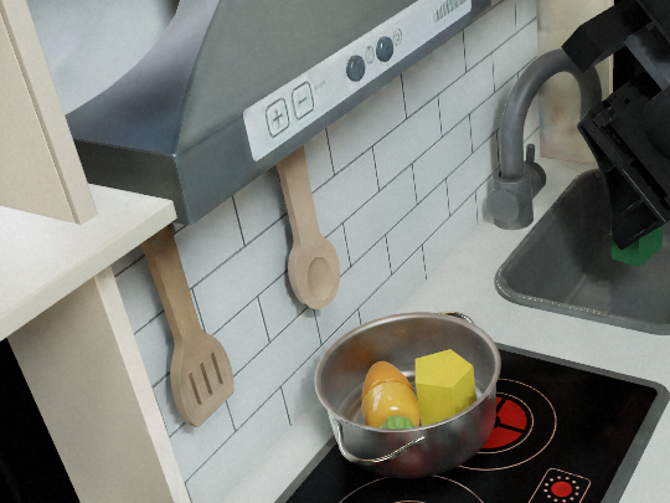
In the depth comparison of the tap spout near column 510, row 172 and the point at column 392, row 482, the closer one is the point at column 392, row 482.
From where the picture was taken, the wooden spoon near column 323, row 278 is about 0.602 m away.
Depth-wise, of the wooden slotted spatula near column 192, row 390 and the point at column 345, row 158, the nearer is the wooden slotted spatula near column 192, row 390.
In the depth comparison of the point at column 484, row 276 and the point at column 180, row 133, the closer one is the point at column 180, row 133.
